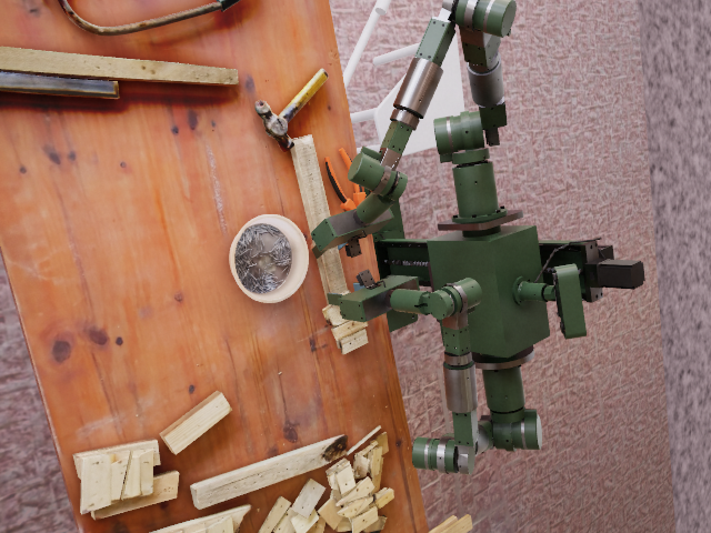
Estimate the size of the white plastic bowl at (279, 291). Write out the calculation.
True size ≈ 17.5 cm
Opposite edges: (240, 288), (299, 228)
Size in pixels = √((299 - 240)² + (288 - 228)²) = 84 px
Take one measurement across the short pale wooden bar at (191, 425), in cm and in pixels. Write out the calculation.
True size ≈ 13.5 cm
Opposite edges: (166, 445), (226, 399)
Size in pixels = √((226 - 166)² + (445 - 399)²) = 76 px
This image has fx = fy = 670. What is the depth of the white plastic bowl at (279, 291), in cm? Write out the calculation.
Distance from the camera = focal length × true size / size in pixels = 670 × 17.5 / 84 = 139.6 cm
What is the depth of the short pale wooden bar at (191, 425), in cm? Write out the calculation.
Distance from the camera = focal length × true size / size in pixels = 670 × 13.5 / 76 = 119.0 cm
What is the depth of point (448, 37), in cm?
116.2
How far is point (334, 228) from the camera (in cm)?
126.2
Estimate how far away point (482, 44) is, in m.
1.18
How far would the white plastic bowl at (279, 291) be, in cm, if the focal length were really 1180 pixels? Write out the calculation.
Distance from the camera = focal length × true size / size in pixels = 1180 × 17.5 / 84 = 245.8 cm
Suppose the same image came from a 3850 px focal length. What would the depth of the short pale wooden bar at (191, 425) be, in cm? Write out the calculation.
Distance from the camera = focal length × true size / size in pixels = 3850 × 13.5 / 76 = 683.9 cm
